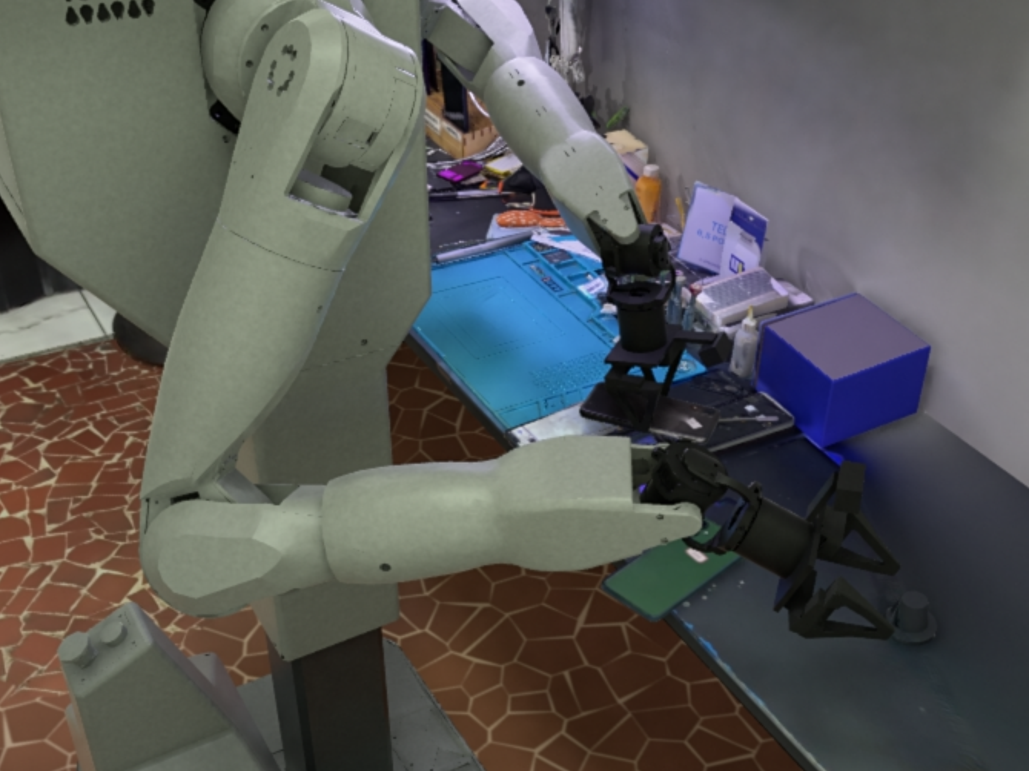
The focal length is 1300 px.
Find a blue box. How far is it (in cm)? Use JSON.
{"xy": [805, 352], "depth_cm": 165.3}
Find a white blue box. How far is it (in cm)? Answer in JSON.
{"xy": [745, 226], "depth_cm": 189.5}
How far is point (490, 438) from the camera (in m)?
2.998
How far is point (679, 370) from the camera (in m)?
1.788
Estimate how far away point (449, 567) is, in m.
1.158
